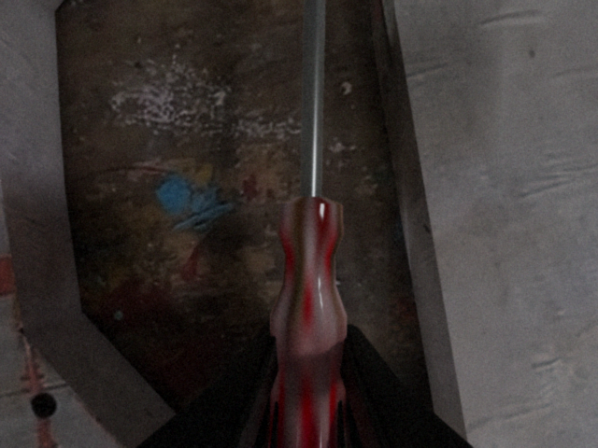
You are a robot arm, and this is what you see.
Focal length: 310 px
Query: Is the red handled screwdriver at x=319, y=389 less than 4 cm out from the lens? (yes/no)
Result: no
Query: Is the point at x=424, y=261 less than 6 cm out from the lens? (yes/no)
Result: no
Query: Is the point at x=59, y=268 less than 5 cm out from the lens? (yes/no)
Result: no
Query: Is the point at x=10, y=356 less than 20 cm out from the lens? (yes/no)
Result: yes
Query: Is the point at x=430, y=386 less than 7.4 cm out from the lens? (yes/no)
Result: no
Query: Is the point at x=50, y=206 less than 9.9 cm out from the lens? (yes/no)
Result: no
